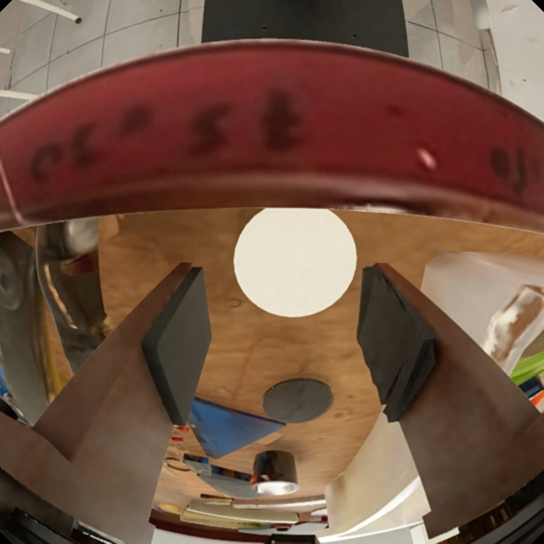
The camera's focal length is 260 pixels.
### Quick one: in the hand's frame, is the white round cap up or down from the tool line, and how far (m)?
0.009 metres up

### Quick one: in the hand's frame, is the blue triangular plate at x=216, y=427 up or down from the tool line, and how far?
Options: 0.091 metres up | 0.091 metres down
0.091 metres down

### Quick one: in the hand's frame, is the long cream bar at x=277, y=516 up or down from the tool line, and how far?
Options: 0.306 metres down | 0.306 metres up
0.306 metres down

### Quick one: in the hand's frame, is the dark grey round disc at x=288, y=409 up or down from the tool line, and how far?
Options: 0.070 metres up | 0.070 metres down
0.070 metres down

### Quick one: in the hand's frame, is the spot at x=296, y=413 up or down from the tool line, and how far?
Options: 0.074 metres up | 0.074 metres down
0.074 metres down

### Quick one: in the hand's frame, is the spot at x=4, y=233 up or down from the tool line, and how far?
Options: 0.027 metres down | 0.027 metres up
0.027 metres up

### To point the jaws dead-on at the spot at x=474, y=254, how much should they move horizontally and vertically in the tool frame?
Options: 0.073 metres to the right, 0.015 metres up | 0.073 metres to the left, 0.015 metres up
0.073 metres to the right, 0.015 metres up

### Must the end effector translate rightward to align with the blue triangular plate at x=216, y=427?
Options: No | Yes
No

